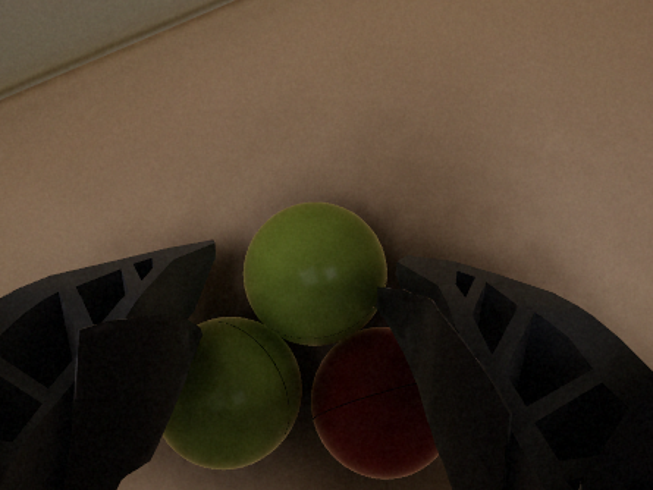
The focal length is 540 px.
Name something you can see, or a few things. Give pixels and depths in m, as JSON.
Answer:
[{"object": "green ball", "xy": [317, 258], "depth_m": 0.114}]

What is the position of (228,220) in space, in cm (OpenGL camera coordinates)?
(-2.7, 0.7, -14.8)

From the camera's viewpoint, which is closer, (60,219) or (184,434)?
(184,434)

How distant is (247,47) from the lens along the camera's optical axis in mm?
152

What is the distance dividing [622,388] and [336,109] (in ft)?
0.348

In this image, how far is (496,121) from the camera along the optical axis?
15.2 centimetres

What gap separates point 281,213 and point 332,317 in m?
0.027

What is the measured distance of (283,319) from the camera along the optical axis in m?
0.117

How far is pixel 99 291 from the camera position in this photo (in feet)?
0.305

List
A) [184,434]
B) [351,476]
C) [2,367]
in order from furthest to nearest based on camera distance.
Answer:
[351,476] → [184,434] → [2,367]

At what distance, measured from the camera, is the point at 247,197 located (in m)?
0.149

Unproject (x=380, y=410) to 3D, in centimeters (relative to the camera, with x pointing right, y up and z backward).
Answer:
(1.1, -3.4, -11.2)

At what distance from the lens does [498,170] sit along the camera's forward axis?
151 mm

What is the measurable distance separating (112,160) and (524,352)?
117 mm

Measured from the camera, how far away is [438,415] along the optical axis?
83mm

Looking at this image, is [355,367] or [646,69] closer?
[355,367]

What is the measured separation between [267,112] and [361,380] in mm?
79

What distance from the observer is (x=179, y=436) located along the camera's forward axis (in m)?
0.114
